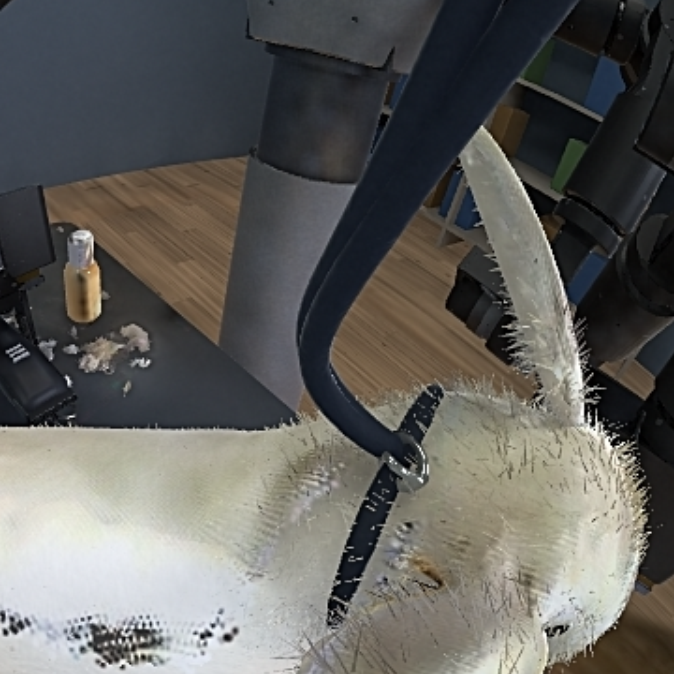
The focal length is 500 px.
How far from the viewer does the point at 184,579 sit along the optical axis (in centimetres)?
12.5

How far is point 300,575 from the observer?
0.129 metres

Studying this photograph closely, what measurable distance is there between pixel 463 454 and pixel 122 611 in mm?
105

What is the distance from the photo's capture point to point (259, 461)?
6.10 inches

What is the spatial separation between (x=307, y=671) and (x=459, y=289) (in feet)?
1.485

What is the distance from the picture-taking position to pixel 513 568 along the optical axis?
0.114m

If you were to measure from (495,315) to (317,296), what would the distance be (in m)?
0.411

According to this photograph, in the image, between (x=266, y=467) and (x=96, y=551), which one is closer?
(x=96, y=551)

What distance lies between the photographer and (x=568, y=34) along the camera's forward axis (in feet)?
1.551

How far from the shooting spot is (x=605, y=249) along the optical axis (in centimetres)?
43.5

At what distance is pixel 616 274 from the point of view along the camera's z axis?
279 mm

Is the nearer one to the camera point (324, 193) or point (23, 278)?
point (23, 278)

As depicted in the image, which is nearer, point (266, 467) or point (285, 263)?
point (266, 467)

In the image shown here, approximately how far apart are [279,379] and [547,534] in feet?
2.433

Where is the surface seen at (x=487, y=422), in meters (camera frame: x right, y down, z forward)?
(0.045, 0.024, 0.141)

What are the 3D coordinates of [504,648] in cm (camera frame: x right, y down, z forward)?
(3.7, 6.1, 8.4)

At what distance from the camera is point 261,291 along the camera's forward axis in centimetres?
73.7
